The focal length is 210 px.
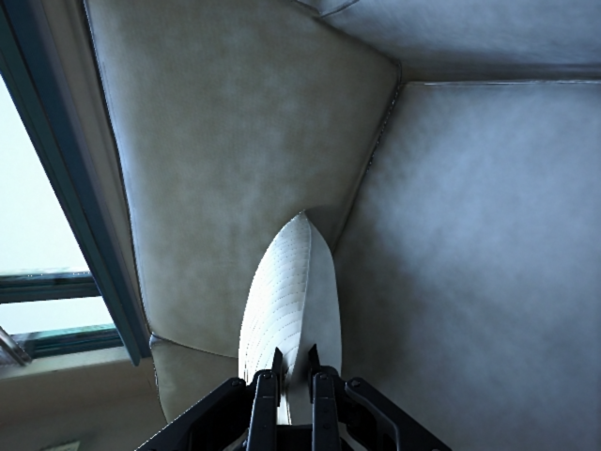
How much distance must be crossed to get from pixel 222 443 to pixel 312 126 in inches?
12.78

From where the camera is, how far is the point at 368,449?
111 mm

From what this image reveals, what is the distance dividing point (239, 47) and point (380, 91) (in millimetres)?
195

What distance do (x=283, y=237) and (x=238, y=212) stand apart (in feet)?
0.389

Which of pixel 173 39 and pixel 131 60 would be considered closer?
pixel 173 39

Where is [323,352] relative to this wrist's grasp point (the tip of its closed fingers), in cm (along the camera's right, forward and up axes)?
(2.4, 1.1, -0.2)

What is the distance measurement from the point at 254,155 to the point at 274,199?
7.9cm

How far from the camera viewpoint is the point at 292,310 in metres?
0.191

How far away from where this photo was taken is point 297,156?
0.322m

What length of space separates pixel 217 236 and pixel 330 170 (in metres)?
0.254

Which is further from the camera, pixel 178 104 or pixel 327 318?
pixel 178 104

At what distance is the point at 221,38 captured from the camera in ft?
0.877

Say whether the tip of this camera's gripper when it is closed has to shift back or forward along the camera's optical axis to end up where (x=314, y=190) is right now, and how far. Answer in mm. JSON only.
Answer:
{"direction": "forward", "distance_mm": 176}

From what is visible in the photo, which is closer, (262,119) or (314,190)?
(262,119)

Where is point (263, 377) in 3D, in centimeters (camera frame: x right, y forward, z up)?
(-2.4, 13.8, -9.9)

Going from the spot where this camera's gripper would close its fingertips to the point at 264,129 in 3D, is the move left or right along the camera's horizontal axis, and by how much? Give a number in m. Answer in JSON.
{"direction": "left", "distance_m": 0.048}

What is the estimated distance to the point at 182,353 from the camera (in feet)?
2.521

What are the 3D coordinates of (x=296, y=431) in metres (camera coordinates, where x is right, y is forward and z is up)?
(-0.002, 0.098, -0.096)

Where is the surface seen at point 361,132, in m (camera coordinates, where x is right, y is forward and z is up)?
(0.090, 0.314, 0.138)

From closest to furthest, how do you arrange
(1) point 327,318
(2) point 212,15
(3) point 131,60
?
(1) point 327,318 → (2) point 212,15 → (3) point 131,60

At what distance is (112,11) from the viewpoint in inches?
11.07

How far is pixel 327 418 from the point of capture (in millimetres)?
98

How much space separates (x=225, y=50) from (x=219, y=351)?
764mm

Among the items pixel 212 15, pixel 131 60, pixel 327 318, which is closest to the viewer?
pixel 327 318

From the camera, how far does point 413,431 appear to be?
9.4cm

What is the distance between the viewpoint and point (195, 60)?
280 millimetres

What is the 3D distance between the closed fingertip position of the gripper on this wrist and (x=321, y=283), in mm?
81
